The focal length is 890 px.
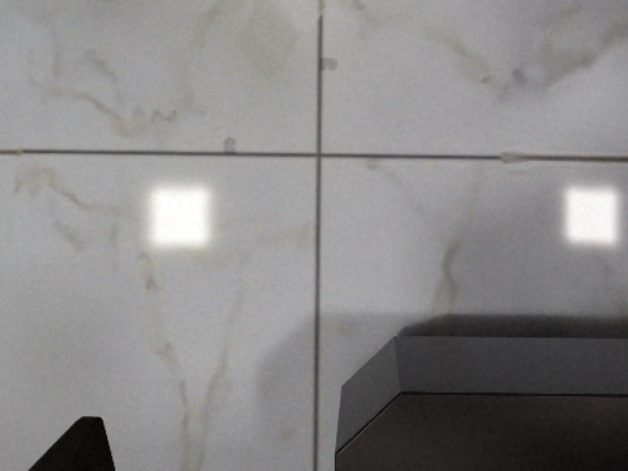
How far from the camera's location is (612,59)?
101.2 cm

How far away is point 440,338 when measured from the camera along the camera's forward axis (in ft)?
3.35

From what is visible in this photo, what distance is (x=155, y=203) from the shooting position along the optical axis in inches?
42.16

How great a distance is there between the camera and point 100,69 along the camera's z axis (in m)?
1.05

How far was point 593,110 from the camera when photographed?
102.2cm

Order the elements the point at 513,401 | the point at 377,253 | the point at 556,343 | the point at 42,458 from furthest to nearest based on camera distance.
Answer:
the point at 377,253, the point at 556,343, the point at 513,401, the point at 42,458

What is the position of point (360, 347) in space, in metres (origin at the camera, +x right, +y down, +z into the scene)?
(0.057, 0.136, 1.079)

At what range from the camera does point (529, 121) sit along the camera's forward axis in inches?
40.45

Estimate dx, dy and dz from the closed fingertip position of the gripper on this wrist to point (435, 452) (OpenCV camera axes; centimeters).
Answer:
(10.3, 17.3, 70.1)

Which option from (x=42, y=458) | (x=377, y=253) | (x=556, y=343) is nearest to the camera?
(x=42, y=458)

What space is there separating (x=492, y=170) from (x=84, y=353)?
54.4cm

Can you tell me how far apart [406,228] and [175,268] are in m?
0.28

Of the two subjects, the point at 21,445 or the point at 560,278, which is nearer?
the point at 560,278

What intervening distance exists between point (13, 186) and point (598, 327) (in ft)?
2.38

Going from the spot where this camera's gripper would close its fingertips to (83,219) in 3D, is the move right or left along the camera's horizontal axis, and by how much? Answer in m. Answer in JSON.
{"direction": "left", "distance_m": 0.289}

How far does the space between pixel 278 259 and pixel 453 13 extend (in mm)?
354

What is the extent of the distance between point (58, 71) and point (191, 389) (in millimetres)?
413

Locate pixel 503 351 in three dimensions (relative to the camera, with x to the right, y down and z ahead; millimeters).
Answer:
(208, 127, 965)

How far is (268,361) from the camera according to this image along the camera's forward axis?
3.574 feet

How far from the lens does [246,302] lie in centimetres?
108.1

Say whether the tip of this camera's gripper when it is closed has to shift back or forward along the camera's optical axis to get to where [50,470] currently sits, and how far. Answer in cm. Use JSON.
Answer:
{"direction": "back", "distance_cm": 1.8}

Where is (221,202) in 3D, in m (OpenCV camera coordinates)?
(-0.110, -0.040, 1.065)

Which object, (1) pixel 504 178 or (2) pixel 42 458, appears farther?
(1) pixel 504 178

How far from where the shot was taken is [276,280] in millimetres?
1074

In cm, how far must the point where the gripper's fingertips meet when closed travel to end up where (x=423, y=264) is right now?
93.6

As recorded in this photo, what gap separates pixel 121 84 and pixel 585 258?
588 mm

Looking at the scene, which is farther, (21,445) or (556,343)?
(21,445)
